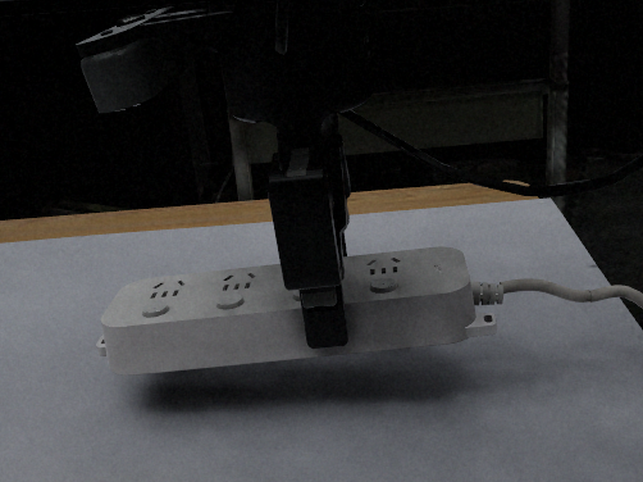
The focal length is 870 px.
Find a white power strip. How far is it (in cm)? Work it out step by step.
Location: (401, 301)
Opposite edges: (102, 329), (503, 289)
Size in pixels = sqrt((503 - 102)^2 + (329 - 289)^2) = 403 px
Actual size ≈ 21.8 cm
Depth = focal length * actual size / size in pixels = 870 * 21.8 / 403 = 47.1 cm
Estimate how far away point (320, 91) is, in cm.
41.1
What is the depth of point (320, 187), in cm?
39.2
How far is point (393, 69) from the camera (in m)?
2.367
